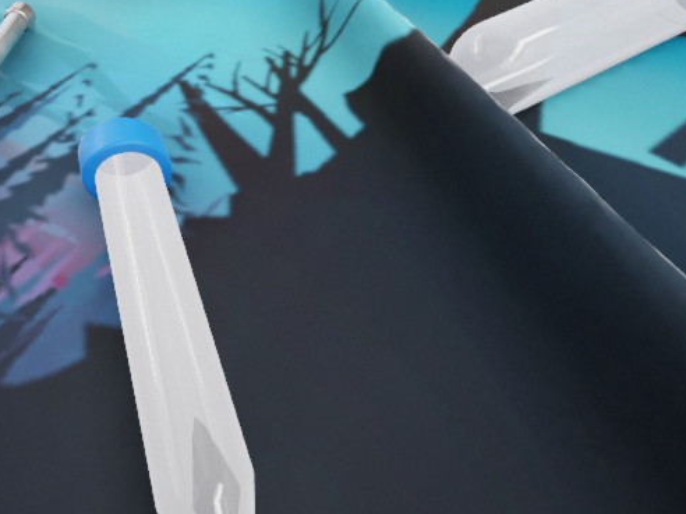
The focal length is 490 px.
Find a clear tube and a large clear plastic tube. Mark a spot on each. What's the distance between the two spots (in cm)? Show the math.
Clear tube: pixel (183, 414), depth ≈ 8.1 cm
Large clear plastic tube: pixel (504, 59), depth ≈ 12.8 cm
Offset in the image plane ≈ 10.4 cm
Depth offset = 12.8 - 8.1 = 4.7 cm
Straight-line distance = sqrt(offset in the image plane^2 + depth offset^2) = sqrt(10.4^2 + 4.7^2) = 11.4 cm
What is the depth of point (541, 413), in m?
0.09
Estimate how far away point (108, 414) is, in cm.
9.9
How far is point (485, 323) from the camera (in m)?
0.10
